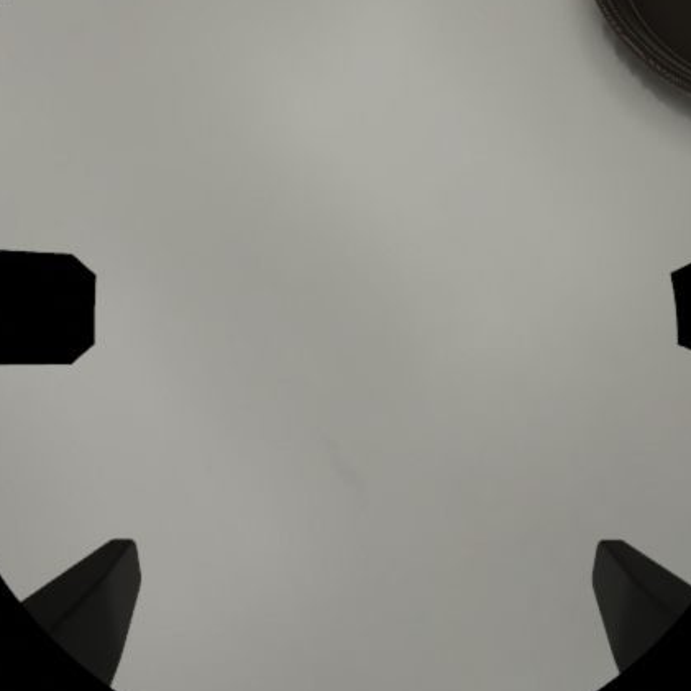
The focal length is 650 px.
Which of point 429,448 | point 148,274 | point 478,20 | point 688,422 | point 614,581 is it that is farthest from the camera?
point 148,274

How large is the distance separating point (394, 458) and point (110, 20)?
1.303 ft

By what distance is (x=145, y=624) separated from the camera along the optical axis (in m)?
0.407

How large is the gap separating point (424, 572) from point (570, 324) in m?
0.156

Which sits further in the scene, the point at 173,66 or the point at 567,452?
the point at 173,66

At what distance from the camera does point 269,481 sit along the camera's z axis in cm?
39.5

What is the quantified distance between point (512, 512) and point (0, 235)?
427mm

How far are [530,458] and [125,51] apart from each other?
412 mm

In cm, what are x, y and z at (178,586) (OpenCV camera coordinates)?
(-10.4, 15.1, 40.4)

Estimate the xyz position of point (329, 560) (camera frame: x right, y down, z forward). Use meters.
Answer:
(-0.009, 0.124, 0.373)

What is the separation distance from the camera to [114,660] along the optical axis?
4.30 inches

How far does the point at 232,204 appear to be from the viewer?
1.447ft

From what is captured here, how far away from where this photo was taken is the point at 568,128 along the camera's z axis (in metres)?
0.371

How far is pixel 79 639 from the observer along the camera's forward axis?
0.098 meters

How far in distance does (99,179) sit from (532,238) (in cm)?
31.4

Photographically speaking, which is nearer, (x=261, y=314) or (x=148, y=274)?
(x=261, y=314)

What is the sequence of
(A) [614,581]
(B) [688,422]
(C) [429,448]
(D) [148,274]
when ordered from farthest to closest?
1. (D) [148,274]
2. (C) [429,448]
3. (B) [688,422]
4. (A) [614,581]

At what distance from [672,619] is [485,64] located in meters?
0.368

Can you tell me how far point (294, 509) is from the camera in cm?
38.6

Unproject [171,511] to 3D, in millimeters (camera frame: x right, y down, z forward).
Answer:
(-111, 106, 415)

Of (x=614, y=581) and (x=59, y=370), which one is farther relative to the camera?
(x=59, y=370)

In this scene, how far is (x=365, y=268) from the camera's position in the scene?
0.399 meters

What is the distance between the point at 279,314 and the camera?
414mm
